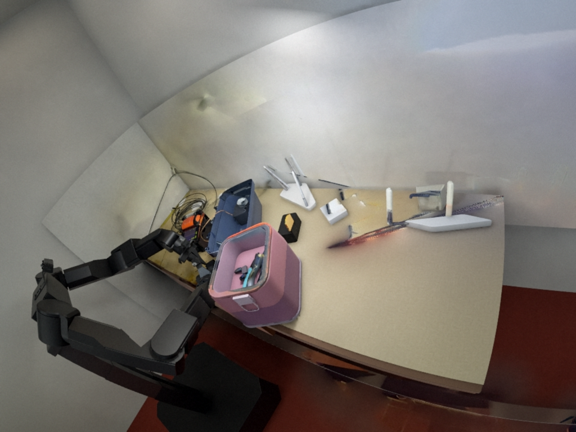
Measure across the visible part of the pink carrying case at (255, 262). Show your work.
True size ~ 32.1 cm
Edge pixels: (255, 225), (255, 327)
Size in the image = 327 - 225 = 102 px
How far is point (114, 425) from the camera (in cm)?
130.5
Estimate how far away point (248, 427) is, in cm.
102.6
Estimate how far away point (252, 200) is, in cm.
108.5
